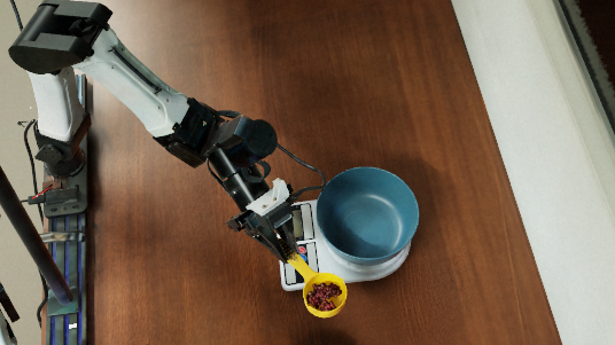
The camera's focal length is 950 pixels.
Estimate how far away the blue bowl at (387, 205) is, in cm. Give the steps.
Physical span ≈ 17.0 cm
Edge pixels: (331, 179), (402, 250)
Apparent span = √((402 - 331)² + (250 - 179)²) = 100 px
Distance = focal length × physical span / apparent span = 950 × 17.0 / 100 = 161.5 cm
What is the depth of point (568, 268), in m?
1.455
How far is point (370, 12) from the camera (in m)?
1.937
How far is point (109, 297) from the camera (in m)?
1.525
